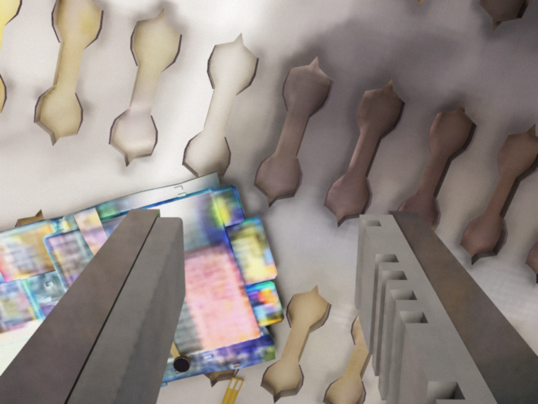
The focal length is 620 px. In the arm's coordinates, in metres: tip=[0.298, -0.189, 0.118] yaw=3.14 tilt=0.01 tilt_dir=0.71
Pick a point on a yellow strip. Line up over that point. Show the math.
Yellow strip: at (231, 392)
Where the gripper would land: (272, 153)
Offset right in the image: about -0.009 m
Offset up in the image: about -0.056 m
Image right, in the arm's axes = (cos(yaw), sin(yaw)) = (cos(3.14), sin(3.14)) = (-1.000, 0.002)
Image up, in the arm's axes = (-sin(yaw), cos(yaw)) = (-0.002, -1.000)
Move = offset right * image right + offset up * image up = -0.009 * (-1.000, 0.002) + (-0.056) * (-0.002, -1.000) = (0.009, 0.056) m
New position = tip + move = (0.298, -0.189) + (0.009, 0.056) = (0.307, -0.133) m
Length of the move = sqrt(0.009^2 + 0.056^2) = 0.057 m
Lined up already (within 0.02 m)? 0.057 >= 0.02, so no
